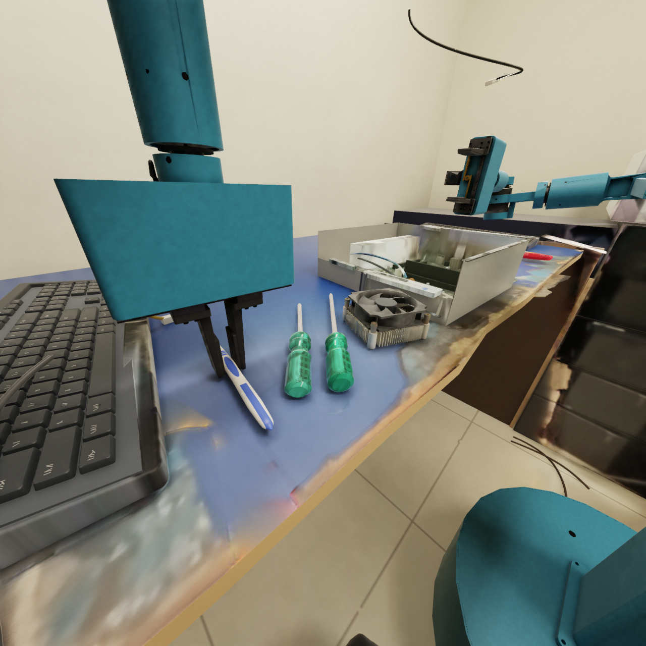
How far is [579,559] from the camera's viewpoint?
1.842 feet

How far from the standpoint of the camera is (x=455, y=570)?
1.794ft

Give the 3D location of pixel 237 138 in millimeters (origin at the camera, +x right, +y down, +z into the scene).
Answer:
(-239, -518, 707)

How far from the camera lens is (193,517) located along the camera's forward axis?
148mm

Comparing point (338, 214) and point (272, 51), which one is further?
point (338, 214)

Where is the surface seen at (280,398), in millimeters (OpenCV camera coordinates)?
(-39, 70, 232)

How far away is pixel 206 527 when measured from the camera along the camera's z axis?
14.3 cm

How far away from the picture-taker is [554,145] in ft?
3.783

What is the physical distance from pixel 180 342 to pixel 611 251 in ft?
4.098

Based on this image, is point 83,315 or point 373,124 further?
point 373,124

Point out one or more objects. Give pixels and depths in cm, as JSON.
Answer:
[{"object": "black boxes", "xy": [582, 441], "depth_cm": 101.6}, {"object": "green handled screwdriver", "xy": [336, 352], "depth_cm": 25.9}, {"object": "thin cable", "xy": [11, 390], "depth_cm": 16.2}]

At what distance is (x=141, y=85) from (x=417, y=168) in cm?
156.7

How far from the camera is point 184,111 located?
0.145 m

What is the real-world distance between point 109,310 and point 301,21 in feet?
3.338

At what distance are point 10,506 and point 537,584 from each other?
854mm

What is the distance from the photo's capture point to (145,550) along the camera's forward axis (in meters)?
0.134

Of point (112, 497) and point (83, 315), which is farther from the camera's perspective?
point (83, 315)

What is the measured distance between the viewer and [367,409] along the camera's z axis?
0.731 ft
